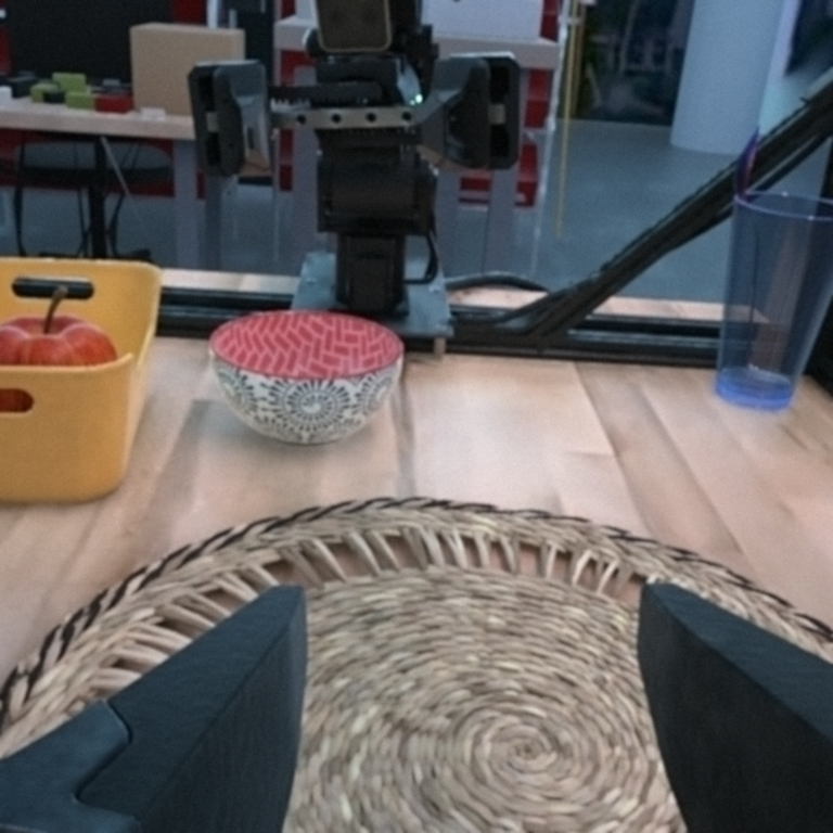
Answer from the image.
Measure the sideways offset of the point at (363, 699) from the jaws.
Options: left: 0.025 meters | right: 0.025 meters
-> left: 0.025 meters
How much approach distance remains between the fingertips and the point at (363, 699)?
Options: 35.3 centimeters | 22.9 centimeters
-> 22.9 centimeters
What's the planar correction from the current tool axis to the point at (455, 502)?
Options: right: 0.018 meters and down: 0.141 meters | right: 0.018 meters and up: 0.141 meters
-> right: 0.018 meters and down: 0.141 meters
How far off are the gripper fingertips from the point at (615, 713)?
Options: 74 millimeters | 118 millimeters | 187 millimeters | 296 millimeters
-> 296 millimeters
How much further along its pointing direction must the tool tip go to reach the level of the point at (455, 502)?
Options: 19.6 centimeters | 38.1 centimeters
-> 38.1 centimeters
